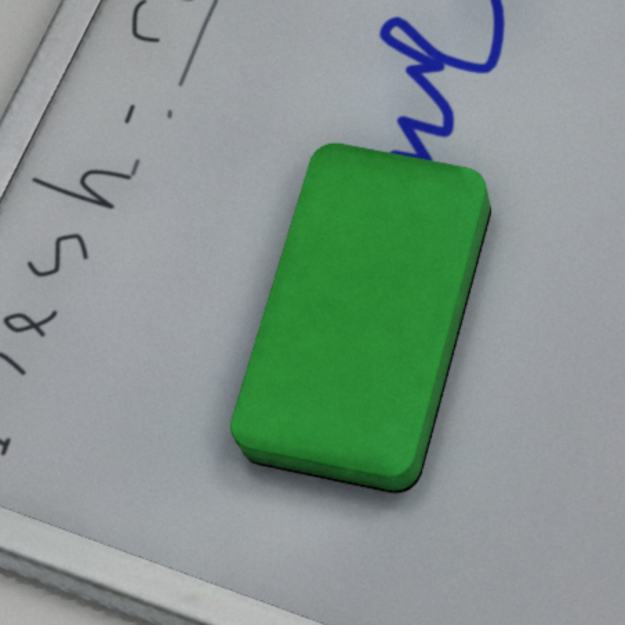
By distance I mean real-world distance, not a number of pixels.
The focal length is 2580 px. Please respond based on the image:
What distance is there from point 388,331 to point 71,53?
151mm

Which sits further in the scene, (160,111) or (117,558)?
(160,111)

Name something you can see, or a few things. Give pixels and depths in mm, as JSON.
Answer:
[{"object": "green eraser", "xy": [331, 369], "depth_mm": 773}]

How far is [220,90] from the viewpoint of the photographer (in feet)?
2.753

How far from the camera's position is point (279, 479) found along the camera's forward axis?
30.62 inches

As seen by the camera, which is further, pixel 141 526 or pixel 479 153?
pixel 479 153

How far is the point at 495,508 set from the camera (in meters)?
0.770

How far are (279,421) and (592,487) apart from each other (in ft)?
0.314

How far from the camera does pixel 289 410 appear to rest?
2.519 feet

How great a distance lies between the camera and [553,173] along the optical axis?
821mm

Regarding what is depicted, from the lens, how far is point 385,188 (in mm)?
799

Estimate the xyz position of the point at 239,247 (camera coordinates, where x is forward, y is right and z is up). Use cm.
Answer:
(81.4, -2.3, 2.0)

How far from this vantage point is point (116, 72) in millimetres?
844

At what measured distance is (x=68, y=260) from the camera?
2.672 feet

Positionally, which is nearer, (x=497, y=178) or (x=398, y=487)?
(x=398, y=487)

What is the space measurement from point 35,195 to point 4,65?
57 millimetres

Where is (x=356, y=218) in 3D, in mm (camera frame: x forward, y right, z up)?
(795, 14, 29)

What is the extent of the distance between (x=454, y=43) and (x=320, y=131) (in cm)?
5.4
